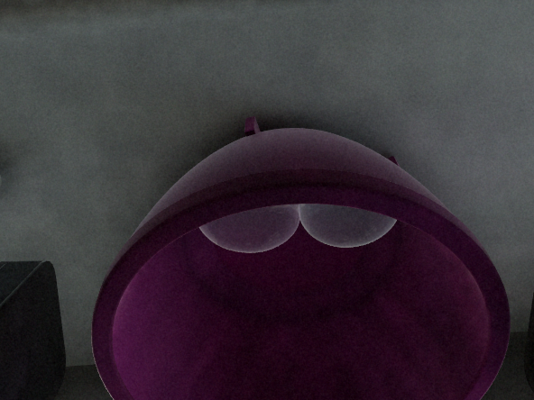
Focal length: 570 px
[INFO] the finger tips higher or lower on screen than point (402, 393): Higher.
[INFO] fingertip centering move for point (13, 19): Left by 4.5 cm, then up by 4.5 cm.
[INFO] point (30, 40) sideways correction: Left by 4.2 cm.
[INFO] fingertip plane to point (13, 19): 0.6 cm.
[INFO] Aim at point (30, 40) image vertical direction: Up.
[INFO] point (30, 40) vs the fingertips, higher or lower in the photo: Higher.
